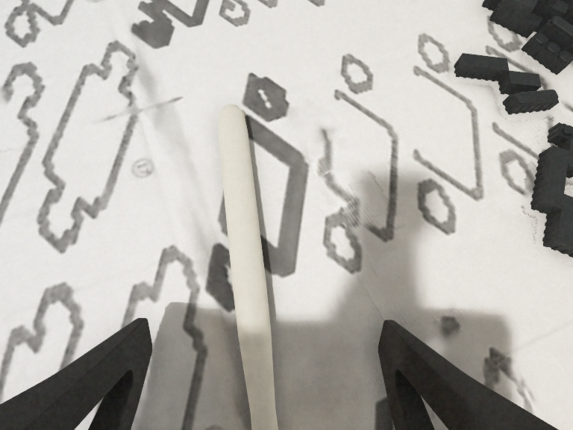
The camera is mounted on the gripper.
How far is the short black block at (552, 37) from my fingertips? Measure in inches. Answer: approx. 7.7 in
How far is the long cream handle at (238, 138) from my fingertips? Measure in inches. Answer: approx. 3.0 in
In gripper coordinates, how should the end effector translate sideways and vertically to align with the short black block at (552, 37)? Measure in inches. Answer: right by 5.6 in, up by 3.6 in
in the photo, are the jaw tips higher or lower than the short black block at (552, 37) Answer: lower
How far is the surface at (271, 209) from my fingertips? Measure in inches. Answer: approx. 1.9 in
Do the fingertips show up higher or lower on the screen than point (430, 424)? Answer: higher
